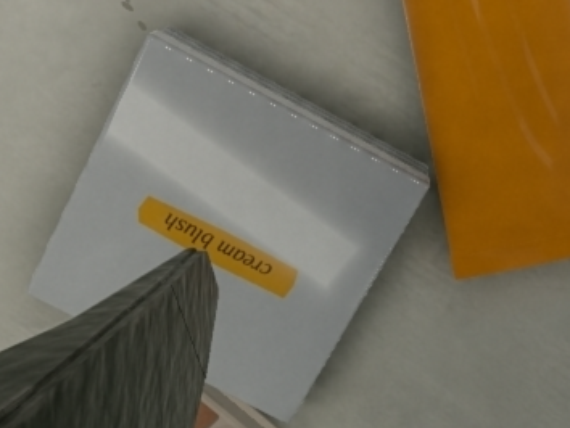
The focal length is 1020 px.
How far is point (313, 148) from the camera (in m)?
0.230
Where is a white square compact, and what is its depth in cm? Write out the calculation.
Location: (285, 303)
Opposite edges: (90, 155), (365, 294)
Size in pixels = √((365 - 90)² + (294 - 155)²) = 308 px
Physical size ≈ 7.1 cm
Distance = focal length × physical size / size in pixels = 1020 × 7.1 / 308 = 23.5 cm
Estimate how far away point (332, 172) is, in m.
0.232
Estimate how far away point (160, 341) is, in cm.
12.3
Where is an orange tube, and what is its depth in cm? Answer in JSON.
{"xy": [493, 13], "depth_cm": 21.2}
